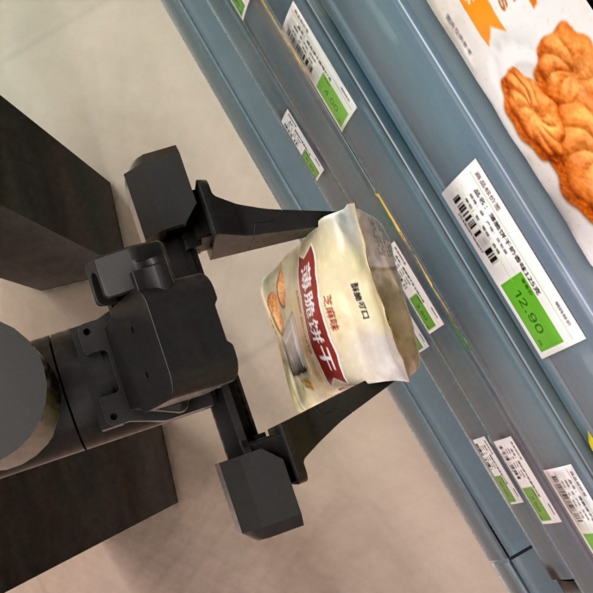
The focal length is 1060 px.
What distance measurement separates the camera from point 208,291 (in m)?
0.441

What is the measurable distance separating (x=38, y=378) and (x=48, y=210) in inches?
34.76

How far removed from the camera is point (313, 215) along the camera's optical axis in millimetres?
522

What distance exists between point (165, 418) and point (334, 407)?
0.269 feet

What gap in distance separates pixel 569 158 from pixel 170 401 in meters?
0.189

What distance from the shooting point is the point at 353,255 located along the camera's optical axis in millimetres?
506

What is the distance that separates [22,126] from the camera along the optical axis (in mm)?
1224

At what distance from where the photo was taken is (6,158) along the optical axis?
3.726ft

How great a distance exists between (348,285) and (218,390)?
0.080 metres

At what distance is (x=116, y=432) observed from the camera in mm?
489

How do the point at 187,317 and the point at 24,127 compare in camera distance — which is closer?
the point at 187,317

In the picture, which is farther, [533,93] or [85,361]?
[85,361]

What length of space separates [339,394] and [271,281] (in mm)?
117

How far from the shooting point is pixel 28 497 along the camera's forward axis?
3.148 ft

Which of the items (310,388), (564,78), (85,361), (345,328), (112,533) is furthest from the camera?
(112,533)

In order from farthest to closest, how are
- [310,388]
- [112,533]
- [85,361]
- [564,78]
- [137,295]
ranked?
[112,533] > [310,388] > [85,361] > [137,295] > [564,78]

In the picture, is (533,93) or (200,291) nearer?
(533,93)

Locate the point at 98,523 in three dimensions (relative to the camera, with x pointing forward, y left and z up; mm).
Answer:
(1155, 215, -247)

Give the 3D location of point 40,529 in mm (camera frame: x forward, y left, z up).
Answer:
(969, 234, -213)

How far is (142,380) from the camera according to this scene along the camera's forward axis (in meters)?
0.451

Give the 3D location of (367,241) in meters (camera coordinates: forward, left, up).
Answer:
(0.503, -0.034, 0.026)

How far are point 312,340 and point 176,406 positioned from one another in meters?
0.101

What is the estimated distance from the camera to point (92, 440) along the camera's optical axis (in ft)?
1.599
